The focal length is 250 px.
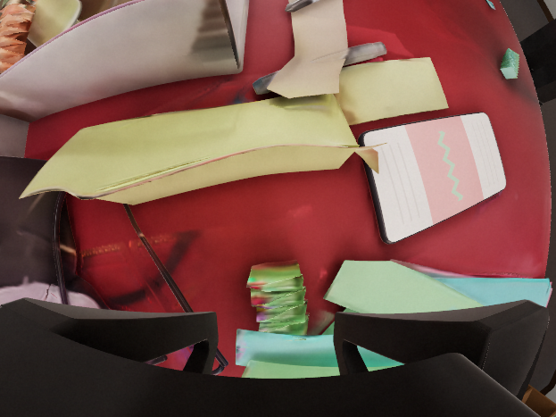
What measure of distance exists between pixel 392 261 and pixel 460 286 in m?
0.075

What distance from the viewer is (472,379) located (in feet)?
0.044

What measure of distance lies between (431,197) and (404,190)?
0.024 m

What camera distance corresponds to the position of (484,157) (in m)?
0.157

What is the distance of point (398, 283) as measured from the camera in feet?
0.517

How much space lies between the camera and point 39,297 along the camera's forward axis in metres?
0.126

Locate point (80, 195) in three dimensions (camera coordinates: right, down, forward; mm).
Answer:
(-109, -7, 106)

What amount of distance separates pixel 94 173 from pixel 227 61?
0.112 metres

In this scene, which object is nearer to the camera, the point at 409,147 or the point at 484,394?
the point at 484,394

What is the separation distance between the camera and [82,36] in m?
0.082

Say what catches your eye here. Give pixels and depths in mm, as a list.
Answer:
- green paper spring [281, 293]: 141 mm
- thin dark rod [180, 296]: 135 mm
- beige paper strip [312, 42]: 158 mm
- long yellow paper sheet [123, 162]: 122 mm
- marker pen [346, 56]: 154 mm
- small yellow paper sheet [359, 91]: 163 mm

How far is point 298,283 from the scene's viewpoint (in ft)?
0.489

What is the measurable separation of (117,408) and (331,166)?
0.522 feet

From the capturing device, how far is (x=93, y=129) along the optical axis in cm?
13.8

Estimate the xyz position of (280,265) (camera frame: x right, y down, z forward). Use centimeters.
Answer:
(0.2, 3.8, 16.2)

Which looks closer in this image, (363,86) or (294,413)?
(294,413)

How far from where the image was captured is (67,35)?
75mm

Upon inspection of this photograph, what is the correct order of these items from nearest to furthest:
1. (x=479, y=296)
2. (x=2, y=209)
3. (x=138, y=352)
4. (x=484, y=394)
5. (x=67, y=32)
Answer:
(x=484, y=394), (x=138, y=352), (x=67, y=32), (x=2, y=209), (x=479, y=296)
